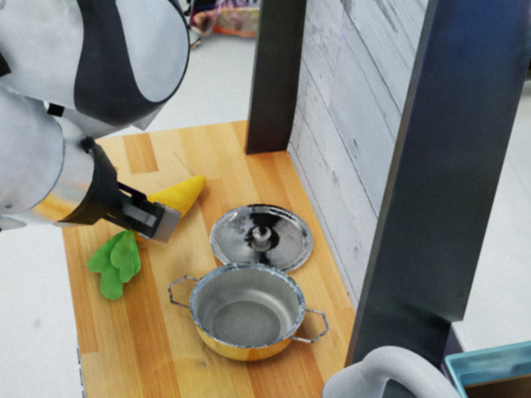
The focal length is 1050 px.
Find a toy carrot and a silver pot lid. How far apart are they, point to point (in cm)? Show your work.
Toy carrot: pixel (122, 254), depth: about 96.0 cm
Silver pot lid: pixel (244, 240), depth: about 99.2 cm
Difference in the image plane: about 11.4 cm
Depth difference = 99.2 - 96.0 = 3.2 cm
Straight-line distance = sqrt(difference in the image plane^2 + depth difference^2) = sqrt(11.4^2 + 3.2^2) = 11.8 cm
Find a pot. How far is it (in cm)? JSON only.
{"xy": [257, 314], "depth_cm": 92.8}
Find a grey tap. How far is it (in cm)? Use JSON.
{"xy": [355, 384], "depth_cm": 66.6}
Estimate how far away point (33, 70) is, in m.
0.681
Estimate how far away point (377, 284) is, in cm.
74.4
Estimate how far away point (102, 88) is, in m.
0.656
